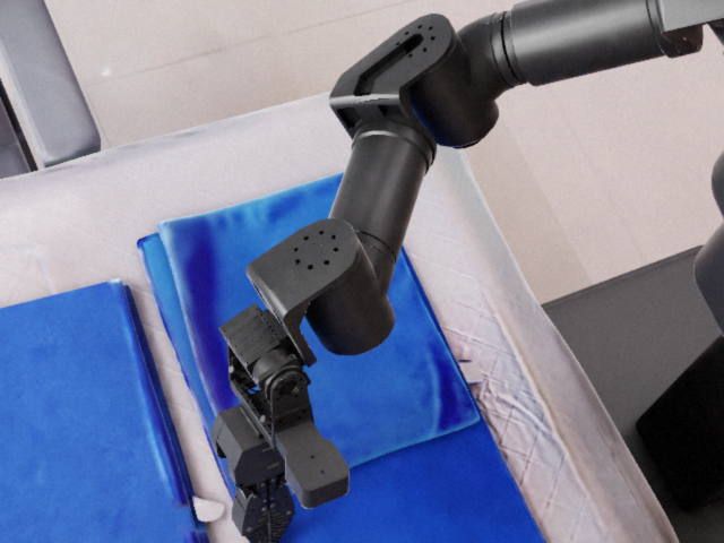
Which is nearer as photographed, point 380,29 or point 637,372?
point 637,372

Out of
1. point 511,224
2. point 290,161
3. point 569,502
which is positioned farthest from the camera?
point 511,224

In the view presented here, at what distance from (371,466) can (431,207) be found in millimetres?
331

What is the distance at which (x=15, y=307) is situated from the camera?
1.65m

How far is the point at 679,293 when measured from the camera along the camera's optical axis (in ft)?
7.63

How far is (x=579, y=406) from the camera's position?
69.10 inches

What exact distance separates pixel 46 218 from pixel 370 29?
1.24 metres

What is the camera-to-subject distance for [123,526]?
61.81 inches

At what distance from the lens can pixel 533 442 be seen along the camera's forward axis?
5.608ft

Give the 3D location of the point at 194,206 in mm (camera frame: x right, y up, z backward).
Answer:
(-190, 73, -1761)

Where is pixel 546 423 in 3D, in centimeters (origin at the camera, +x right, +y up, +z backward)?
(20.4, -16.8, -172.0)

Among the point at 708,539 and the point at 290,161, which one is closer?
the point at 290,161

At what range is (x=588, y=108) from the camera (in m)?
2.85

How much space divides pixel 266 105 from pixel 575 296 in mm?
719

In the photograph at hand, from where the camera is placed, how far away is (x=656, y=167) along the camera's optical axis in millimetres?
2824

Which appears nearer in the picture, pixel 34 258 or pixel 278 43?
pixel 34 258

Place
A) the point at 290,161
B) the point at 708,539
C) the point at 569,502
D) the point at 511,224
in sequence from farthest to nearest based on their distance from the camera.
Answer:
the point at 511,224, the point at 708,539, the point at 290,161, the point at 569,502

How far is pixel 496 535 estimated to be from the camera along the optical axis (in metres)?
1.65

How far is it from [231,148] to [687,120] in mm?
1329

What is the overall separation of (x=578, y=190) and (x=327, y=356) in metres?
1.17

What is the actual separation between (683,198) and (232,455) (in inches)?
60.88

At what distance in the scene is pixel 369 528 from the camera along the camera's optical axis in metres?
1.63

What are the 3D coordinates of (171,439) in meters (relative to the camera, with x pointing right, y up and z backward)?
(-0.199, -0.175, -1.628)
